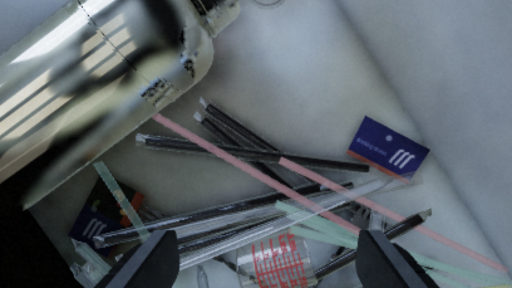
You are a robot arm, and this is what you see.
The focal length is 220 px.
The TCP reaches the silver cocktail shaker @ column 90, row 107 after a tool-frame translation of 9.9 centimeters to the left, 5.5 centimeters up and 4.6 centimeters forward.
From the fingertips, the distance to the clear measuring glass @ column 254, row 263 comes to 6.6 centimeters.
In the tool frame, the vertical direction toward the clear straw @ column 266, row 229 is down.
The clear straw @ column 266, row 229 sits 6.6 centimeters from the gripper's fingertips.
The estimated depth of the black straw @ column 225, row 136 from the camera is 18.1 centimeters.
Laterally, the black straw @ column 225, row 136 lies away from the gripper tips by 3.5 centimeters to the left.
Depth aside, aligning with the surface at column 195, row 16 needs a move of 4.3 centimeters to the left and 10.5 centimeters up.
